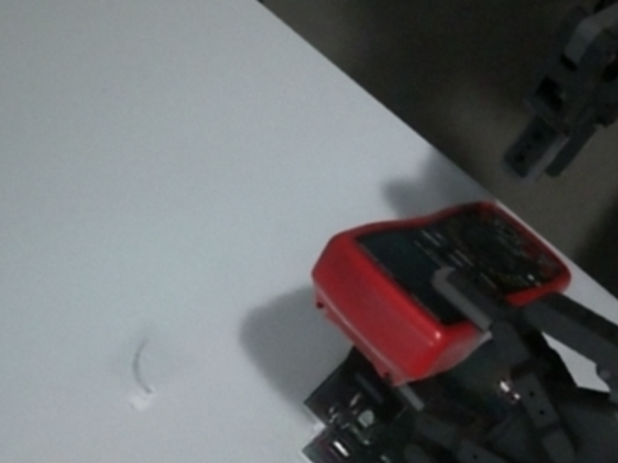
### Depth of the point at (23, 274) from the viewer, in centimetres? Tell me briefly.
The camera is 60 centimetres from the point at (23, 274).

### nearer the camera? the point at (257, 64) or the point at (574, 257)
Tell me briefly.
Should be the point at (257, 64).

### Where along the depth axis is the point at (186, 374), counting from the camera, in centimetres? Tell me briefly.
It's 56 centimetres away.

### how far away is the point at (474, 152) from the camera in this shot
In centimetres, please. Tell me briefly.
134 centimetres, roughly.

